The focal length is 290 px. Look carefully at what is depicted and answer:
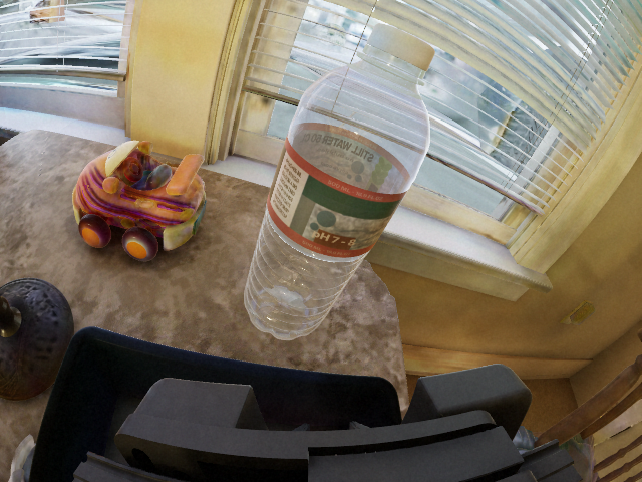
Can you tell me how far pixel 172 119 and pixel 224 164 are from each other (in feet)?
0.346

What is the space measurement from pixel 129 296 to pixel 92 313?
0.103 feet

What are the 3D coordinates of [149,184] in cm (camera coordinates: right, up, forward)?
(-12.8, 4.2, 19.2)

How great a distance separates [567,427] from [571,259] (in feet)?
1.434

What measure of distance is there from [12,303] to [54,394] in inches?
3.89

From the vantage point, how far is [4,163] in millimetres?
196

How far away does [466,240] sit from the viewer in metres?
0.504

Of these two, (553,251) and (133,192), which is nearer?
(133,192)

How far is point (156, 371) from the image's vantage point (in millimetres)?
118

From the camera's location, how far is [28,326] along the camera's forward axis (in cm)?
11.3

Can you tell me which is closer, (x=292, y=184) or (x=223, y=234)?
(x=292, y=184)

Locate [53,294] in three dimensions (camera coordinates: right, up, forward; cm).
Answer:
(-18.7, -3.8, 14.4)

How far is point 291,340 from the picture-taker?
0.666ft

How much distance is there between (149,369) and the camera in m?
0.117

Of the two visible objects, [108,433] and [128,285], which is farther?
[128,285]

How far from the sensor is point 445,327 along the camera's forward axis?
712mm

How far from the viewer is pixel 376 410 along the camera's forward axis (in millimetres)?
142
